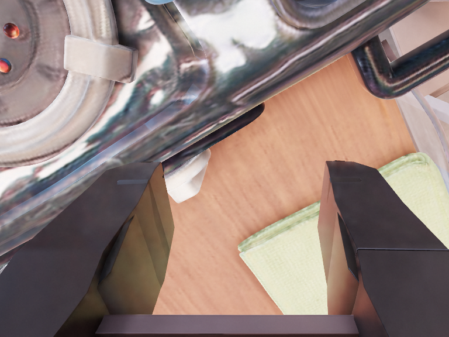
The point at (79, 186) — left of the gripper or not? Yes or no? Yes
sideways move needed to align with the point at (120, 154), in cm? 4.1 centimetres to the left
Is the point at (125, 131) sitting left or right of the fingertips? Left
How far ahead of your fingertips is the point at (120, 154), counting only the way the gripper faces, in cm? About 2.6 centimetres
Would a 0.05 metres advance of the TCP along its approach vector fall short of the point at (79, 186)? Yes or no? No
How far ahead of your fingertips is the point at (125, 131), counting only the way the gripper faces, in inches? About 1.2 inches
